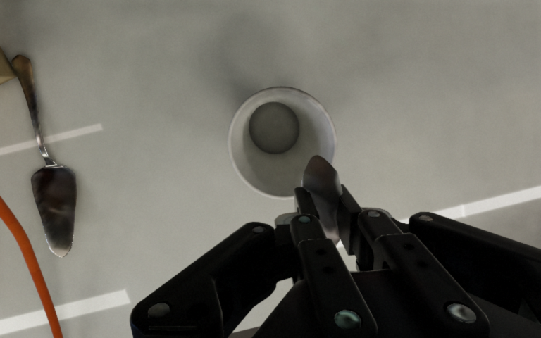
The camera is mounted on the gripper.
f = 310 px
Measured from the camera, the paper cup located at column 276, row 150 is 13.9 in away.
From the lens, the metal serving utensil located at column 61, row 198 is about 13.7 in away.
The range offset of point column 166, row 45 beyond point column 446, row 286 is 9.8 in.
Looking through the camera, point column 425, row 157 is about 14.6 in away.
The distance between the camera and point column 32, row 86 comes out to 12.8 in.
In camera coordinates, point column 291, row 292 has a depth of 3.5 in.
